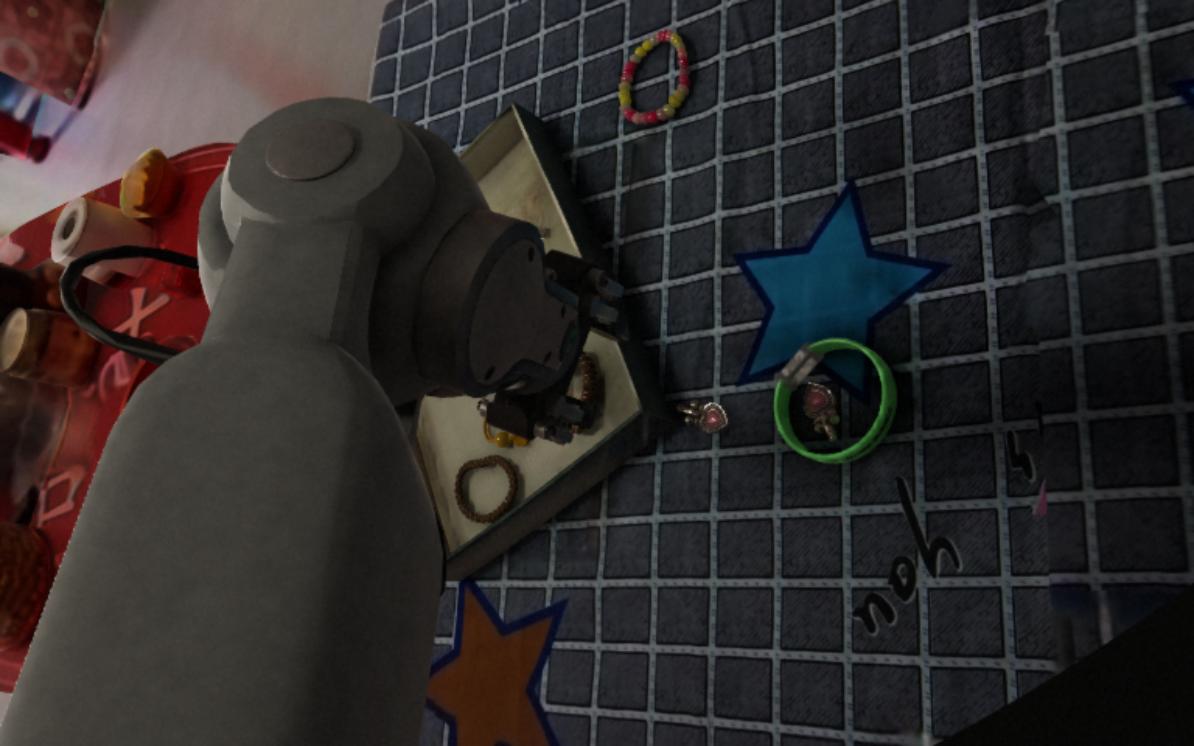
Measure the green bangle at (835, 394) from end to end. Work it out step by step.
Real size: about 7.1 cm
Edges: (835, 337), (835, 462)
Apparent size = 462 - 337 = 125 px
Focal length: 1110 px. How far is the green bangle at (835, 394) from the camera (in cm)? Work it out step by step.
Depth = focal length * real size / apparent size = 1110 * 7.1 / 125 = 63.0 cm
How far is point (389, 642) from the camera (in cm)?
26.5
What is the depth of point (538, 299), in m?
0.360
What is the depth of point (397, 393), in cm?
34.9
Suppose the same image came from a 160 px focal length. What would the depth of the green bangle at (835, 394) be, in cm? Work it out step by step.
Depth = focal length * real size / apparent size = 160 * 7.1 / 125 = 9.1 cm
